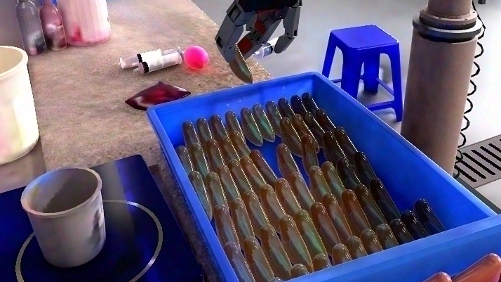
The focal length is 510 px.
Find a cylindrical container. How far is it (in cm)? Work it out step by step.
Location: (80, 221)
Edges: (51, 171), (90, 260)
Apparent size = sqrt((90 - 51)**2 + (260 - 171)**2) = 97 px
True size ~ 14.6 cm
Depth = focal length * true size / apparent size = 510 * 14.6 / 97 = 76.8 cm
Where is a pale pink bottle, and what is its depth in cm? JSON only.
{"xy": [79, 30], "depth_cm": 157.9}
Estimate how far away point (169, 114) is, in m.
1.069
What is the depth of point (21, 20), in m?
1.497
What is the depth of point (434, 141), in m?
1.341
